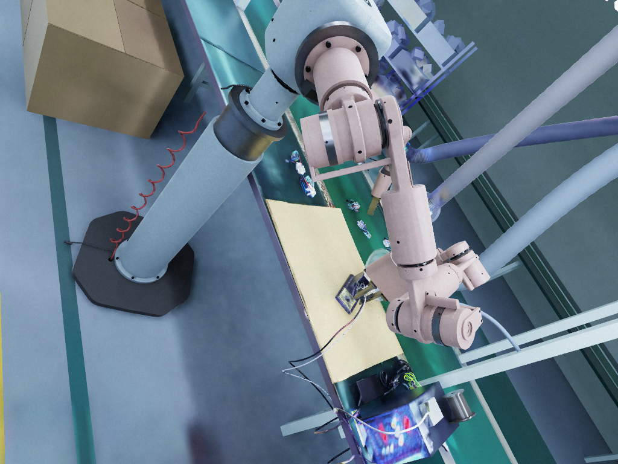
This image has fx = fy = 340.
- Estimate the camera's range to the surface at (x=468, y=339). Round it. Use a full sentence.
- Looking through the camera, the surface at (x=468, y=339) is about 55 cm away.
- Does the surface at (x=45, y=357) fall at a range of less than 200 cm from the camera?
- Yes
- What's the distance from my viewpoint to the soldering iron stand at (x=347, y=284)? Round it. Use a full sentence.
- Seen from the camera, the soldering iron stand at (x=347, y=284) lies at a depth of 115 cm.
- How far into the scene is the surface at (x=430, y=455), counting from the camera? Round it. Use a full sentence.
- The distance between the lens and the surface at (x=430, y=455) is 79 cm.
- Which one is closer up, the small black box at (x=365, y=389) or the surface at (x=203, y=205)? Use a full sentence.
- The nearer to the camera, of the small black box at (x=365, y=389) and the surface at (x=203, y=205), is the small black box at (x=365, y=389).
- how far the surface at (x=442, y=184) from the surface at (x=430, y=455)
Round it. Use a full sentence.
- The real-world distance between the surface at (x=442, y=184) and the surface at (x=430, y=455) is approximately 103 cm.
